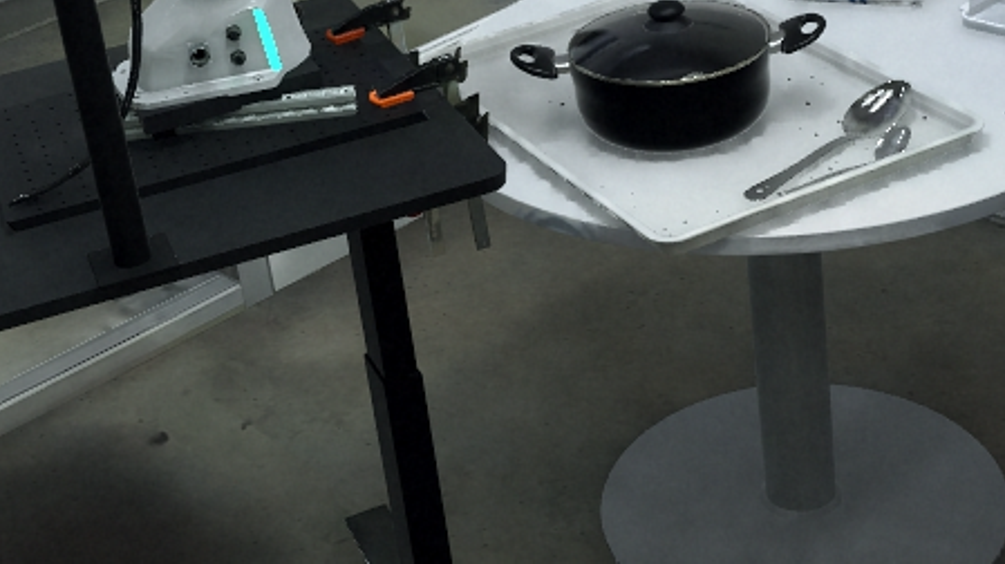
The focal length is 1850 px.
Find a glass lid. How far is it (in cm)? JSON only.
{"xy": [639, 36], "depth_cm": 222.0}
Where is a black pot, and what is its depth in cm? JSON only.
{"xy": [726, 113], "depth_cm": 217.4}
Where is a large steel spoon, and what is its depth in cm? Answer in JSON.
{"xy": [856, 121], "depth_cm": 220.7}
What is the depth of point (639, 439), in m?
2.884
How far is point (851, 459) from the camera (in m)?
2.758
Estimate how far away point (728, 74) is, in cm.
215.5
